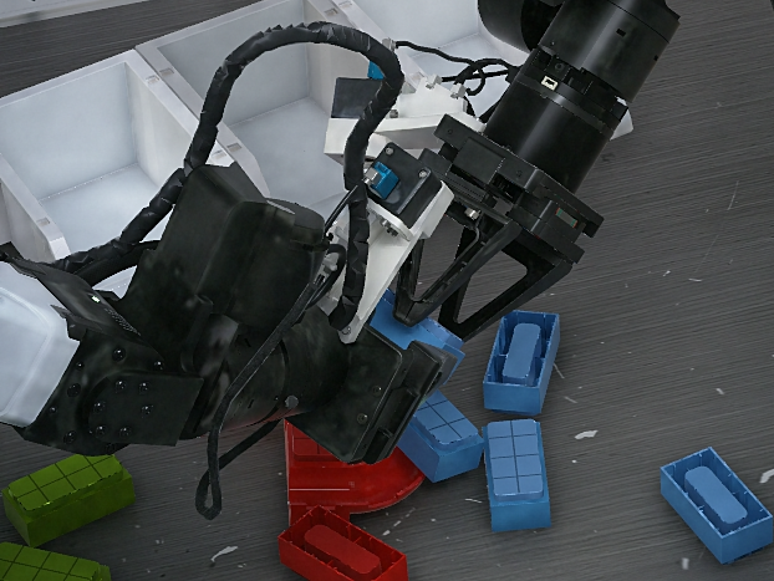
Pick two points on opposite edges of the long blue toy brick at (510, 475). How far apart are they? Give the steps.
Real size ≈ 3.2 cm
Endpoints: (486, 478), (546, 471)
Size in pixels = sqrt((546 - 486)^2 + (478 - 471)^2) = 60 px
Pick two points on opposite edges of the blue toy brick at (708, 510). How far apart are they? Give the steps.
Real size ≈ 3.7 cm
Endpoints: (690, 527), (742, 482)
Size in pixels = sqrt((742 - 690)^2 + (527 - 482)^2) = 69 px
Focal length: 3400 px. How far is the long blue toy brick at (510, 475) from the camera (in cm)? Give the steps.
Depth = focal length * real size / size in pixels = 3400 * 3.2 / 60 = 181.3 cm
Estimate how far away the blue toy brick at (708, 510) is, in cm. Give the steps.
Depth = focal length * real size / size in pixels = 3400 * 3.7 / 69 = 182.3 cm
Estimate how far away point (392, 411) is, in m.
1.654
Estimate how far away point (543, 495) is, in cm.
181.8
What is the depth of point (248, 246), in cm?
153.6
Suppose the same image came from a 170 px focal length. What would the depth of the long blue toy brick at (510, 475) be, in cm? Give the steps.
Depth = focal length * real size / size in pixels = 170 * 3.2 / 60 = 9.1 cm
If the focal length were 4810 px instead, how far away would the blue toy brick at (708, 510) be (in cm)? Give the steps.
Depth = focal length * real size / size in pixels = 4810 * 3.7 / 69 = 257.9 cm
